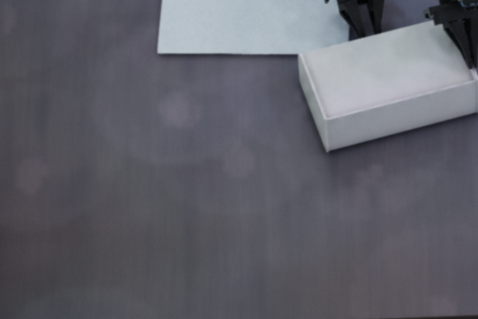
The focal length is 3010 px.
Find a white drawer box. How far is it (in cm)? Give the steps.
Position in the image: (347, 105)
Endpoints: (377, 33), (402, 131)
Size in pixels = √((402 - 377)² + (131 - 33)²) = 101 px
Real size ≈ 15.6 cm
Depth = focal length · real size / size in pixels = 3010 · 15.6 / 101 = 464.9 cm
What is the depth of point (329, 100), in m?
4.490
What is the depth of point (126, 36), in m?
4.669
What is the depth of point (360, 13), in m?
4.688
